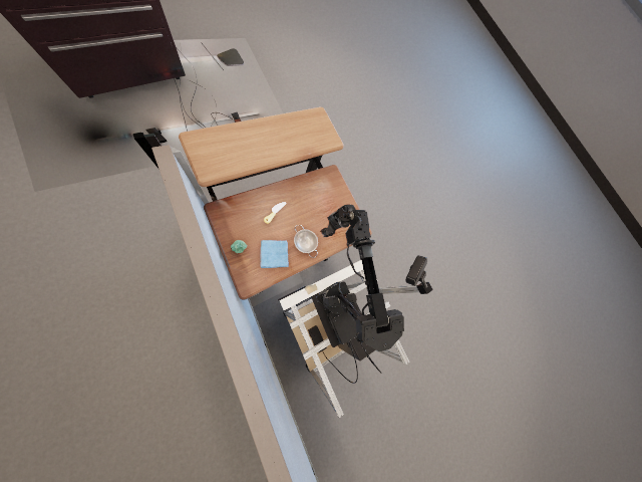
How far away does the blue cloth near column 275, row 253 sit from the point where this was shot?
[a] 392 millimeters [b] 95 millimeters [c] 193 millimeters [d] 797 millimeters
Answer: d
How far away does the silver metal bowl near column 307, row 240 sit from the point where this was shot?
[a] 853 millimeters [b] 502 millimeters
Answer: a
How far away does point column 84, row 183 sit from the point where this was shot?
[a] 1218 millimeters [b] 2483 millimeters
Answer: a
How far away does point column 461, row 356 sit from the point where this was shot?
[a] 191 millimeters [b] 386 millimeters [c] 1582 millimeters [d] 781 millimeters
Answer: c
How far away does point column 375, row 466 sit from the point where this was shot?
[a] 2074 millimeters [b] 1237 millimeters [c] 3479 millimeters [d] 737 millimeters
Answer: b
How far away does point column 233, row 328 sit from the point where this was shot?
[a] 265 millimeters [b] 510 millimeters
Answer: b
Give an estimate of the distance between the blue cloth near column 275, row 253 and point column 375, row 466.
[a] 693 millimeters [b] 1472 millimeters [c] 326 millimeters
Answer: b
